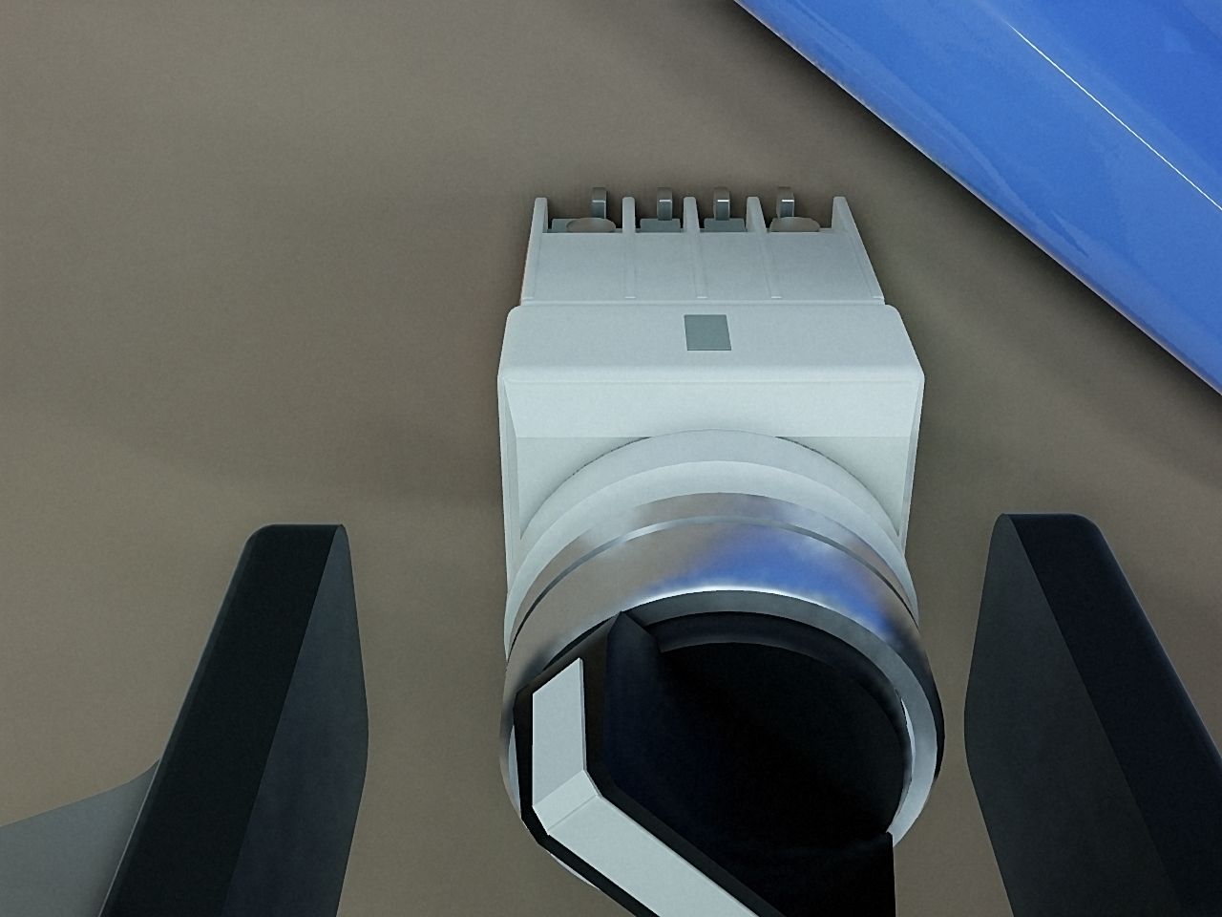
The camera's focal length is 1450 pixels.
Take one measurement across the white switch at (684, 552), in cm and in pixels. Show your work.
Actual size ≈ 2.8 cm
Edges: (506, 553), (904, 551)
Size in pixels = √((904 - 506)² + (553 - 551)²) = 398 px
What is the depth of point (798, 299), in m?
0.112
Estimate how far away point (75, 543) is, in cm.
15.3
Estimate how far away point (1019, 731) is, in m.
0.093
